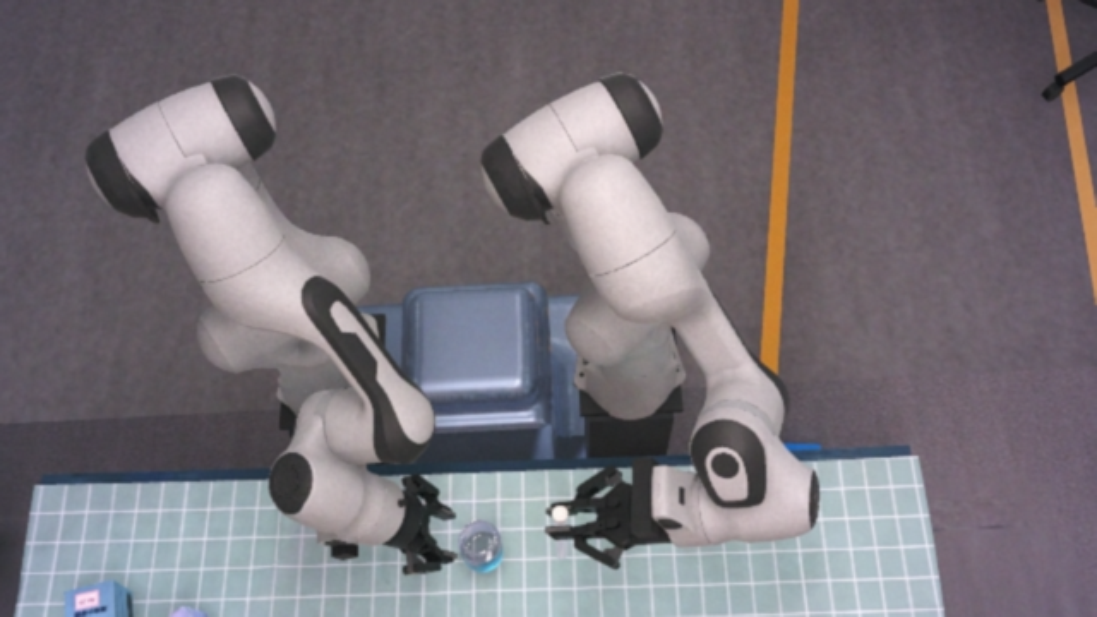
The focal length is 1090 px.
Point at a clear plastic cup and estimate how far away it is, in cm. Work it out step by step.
Location: (480, 535)
Edges: (480, 519), (480, 572)
Size in the image = 572 − 519 = 53 px
True size ≈ 7.8 cm
Distance = focal length × true size / size in the image = 1090 × 7.8 / 53 = 160.4 cm
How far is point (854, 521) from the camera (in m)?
1.714
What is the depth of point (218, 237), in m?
1.189
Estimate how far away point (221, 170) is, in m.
1.201
